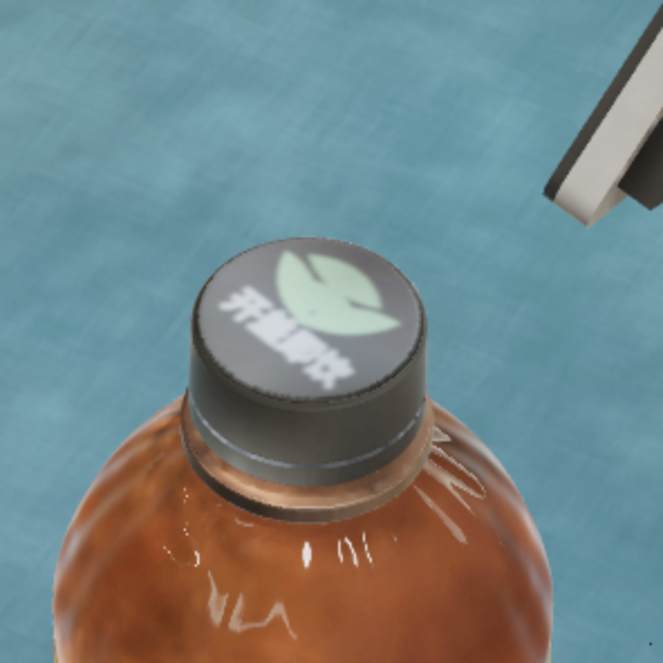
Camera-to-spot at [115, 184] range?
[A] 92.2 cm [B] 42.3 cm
A

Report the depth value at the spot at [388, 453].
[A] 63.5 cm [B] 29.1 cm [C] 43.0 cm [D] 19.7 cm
A

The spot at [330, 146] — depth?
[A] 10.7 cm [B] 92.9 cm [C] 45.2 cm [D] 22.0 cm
B

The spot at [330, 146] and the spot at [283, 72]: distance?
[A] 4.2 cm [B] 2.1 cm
B

